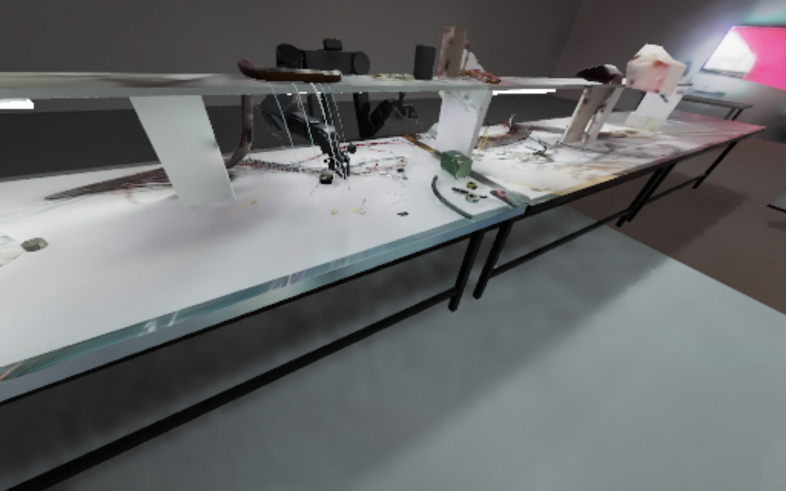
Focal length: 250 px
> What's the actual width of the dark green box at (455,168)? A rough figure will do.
15 cm
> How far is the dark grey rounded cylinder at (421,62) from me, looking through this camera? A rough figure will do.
95 cm
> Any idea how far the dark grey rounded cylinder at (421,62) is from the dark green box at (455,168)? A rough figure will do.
42 cm
